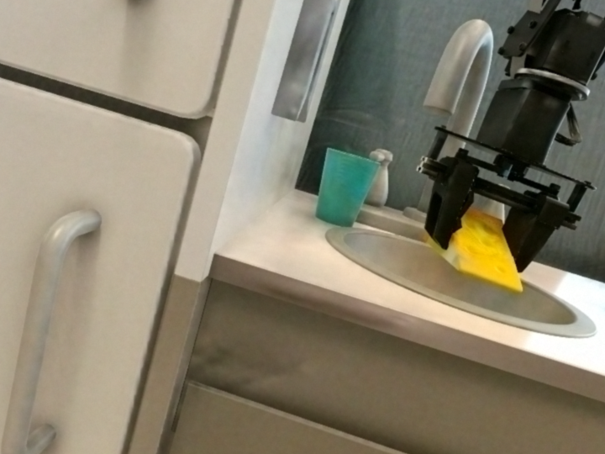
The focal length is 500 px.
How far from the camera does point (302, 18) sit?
23.5cm

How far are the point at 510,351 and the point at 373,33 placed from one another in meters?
0.354

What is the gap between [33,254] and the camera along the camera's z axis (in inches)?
8.13

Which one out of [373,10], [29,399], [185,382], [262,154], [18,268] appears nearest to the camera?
[29,399]

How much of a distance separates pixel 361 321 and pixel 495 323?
6.7 cm

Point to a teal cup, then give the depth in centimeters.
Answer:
(339, 180), 35.2 centimeters

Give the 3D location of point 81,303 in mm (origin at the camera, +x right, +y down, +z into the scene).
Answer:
(-94, 33, 208)

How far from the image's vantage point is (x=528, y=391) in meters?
0.214

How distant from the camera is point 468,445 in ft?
0.723

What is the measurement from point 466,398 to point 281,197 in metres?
0.232

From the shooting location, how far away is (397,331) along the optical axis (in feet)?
0.681

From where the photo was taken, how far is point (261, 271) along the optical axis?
0.208 m

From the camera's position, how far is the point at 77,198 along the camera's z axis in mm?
200

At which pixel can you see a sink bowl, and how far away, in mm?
(460, 291), 372 mm

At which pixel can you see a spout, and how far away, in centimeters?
[469, 79], 39.5 centimeters

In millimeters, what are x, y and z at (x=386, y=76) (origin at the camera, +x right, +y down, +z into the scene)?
(79, -143, 477)

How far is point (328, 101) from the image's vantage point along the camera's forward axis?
0.485m

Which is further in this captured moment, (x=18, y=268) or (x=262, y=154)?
(x=262, y=154)

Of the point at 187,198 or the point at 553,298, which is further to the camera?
the point at 553,298

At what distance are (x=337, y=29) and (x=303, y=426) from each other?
343 millimetres
